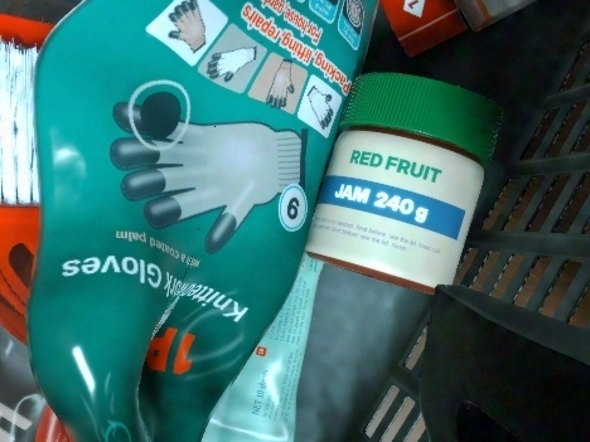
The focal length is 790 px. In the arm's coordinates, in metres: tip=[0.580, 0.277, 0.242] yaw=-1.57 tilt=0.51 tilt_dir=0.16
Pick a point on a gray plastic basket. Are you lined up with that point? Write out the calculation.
Gray plastic basket: at (488, 63)
Going straight down, the gripper lands at: (218, 281)
Error right in the picture ~ 0.130 m
Error up in the picture ~ 0.106 m
Picture right, in the arm's axes = (cos(yaw), sin(yaw)) = (cos(-1.57), sin(-1.57)) = (0.001, -1.000)
Picture up, in the arm's axes = (-sin(yaw), cos(yaw)) = (1.000, 0.001)
Move = error right * picture right + error up * picture up = 0.130 * (0.001, -1.000) + 0.106 * (1.000, 0.001) = (0.106, -0.130) m
New position = tip + move = (0.580, 0.277) + (0.106, -0.130) = (0.686, 0.147) m
Length of the move = sqrt(0.106**2 + (-0.130)**2) = 0.168 m
Lined up (within 0.02 m)? 0.168 >= 0.02, so no
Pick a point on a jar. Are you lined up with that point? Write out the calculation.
Jar: at (367, 203)
Going straight down, the gripper lands at: (218, 281)
Error right in the picture ~ 0.062 m
Error up in the picture ~ 0.033 m
Picture right, in the arm's axes = (cos(yaw), sin(yaw)) = (cos(-1.57), sin(-1.57)) = (0.001, -1.000)
Picture up, in the arm's axes = (-sin(yaw), cos(yaw)) = (1.000, 0.001)
Move = error right * picture right + error up * picture up = 0.062 * (0.001, -1.000) + 0.033 * (1.000, 0.001) = (0.033, -0.062) m
New position = tip + move = (0.580, 0.277) + (0.033, -0.062) = (0.613, 0.215) m
Length of the move = sqrt(0.033**2 + (-0.062)**2) = 0.070 m
Lined up (within 0.02 m)? 0.070 >= 0.02, so no
